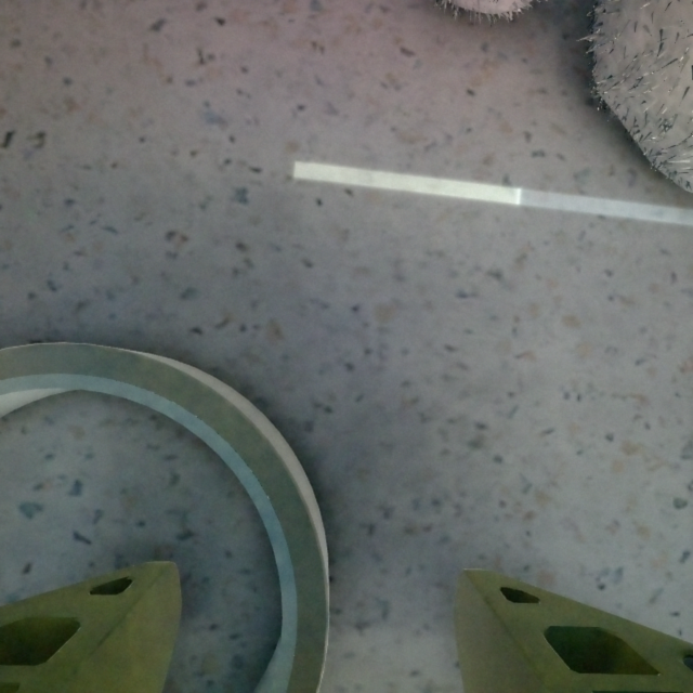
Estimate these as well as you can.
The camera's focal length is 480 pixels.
Which one's nearer to the gripper jaws — the pale ring at x=220, y=408 or the spot at pixel x=81, y=360?
Answer:
pale ring at x=220, y=408
How far does the TCP still need to travel forward to reach the level of the spot at pixel x=504, y=2 (m)?
Answer:
0.043
What lateral offset do the fingertips have to make up to be aligned with the spot at pixel x=504, y=2 (m)? Use signs: + is left.
Answer:
-0.038
By how much should the gripper move forward to bring its tips level with the spot at pixel x=64, y=513 (m)?
Answer:
0.013
In image space from the wrist cam, does the gripper go up or down toward the spot at pixel x=504, y=2?
Answer:
up
